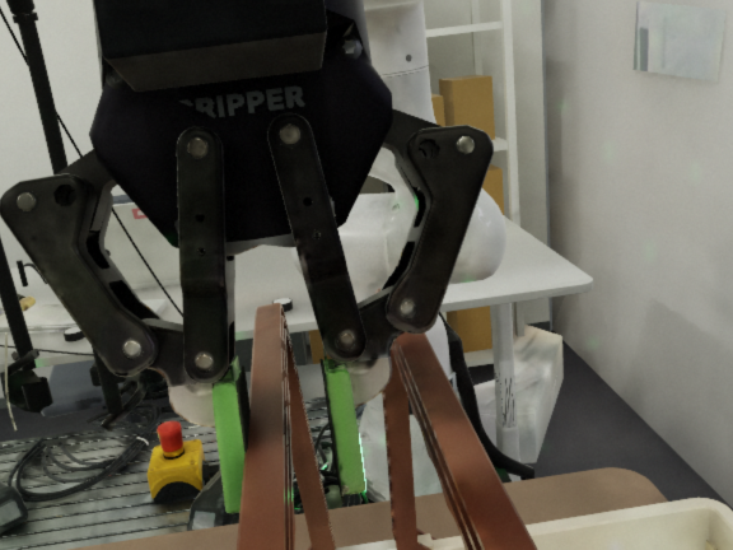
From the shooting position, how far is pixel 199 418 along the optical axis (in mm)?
196

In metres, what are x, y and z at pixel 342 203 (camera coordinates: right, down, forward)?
(-0.007, -0.020, 0.198)

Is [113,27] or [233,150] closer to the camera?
[113,27]

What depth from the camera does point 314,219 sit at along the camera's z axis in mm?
189

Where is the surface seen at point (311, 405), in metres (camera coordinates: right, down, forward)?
(-0.097, 0.227, 1.241)

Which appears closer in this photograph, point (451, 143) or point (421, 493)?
point (451, 143)

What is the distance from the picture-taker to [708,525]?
0.380 m

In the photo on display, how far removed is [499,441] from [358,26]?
1715 millimetres

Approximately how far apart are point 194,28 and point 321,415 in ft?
3.586

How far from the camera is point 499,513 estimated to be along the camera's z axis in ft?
0.533

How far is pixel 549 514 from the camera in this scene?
2.260 ft

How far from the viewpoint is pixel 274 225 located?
195 mm

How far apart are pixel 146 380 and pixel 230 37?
1.134 meters

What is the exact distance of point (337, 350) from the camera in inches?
7.66

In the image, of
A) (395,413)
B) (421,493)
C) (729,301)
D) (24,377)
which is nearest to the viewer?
(395,413)

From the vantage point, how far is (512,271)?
1.427m

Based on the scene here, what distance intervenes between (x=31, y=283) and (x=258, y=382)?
66.01 inches
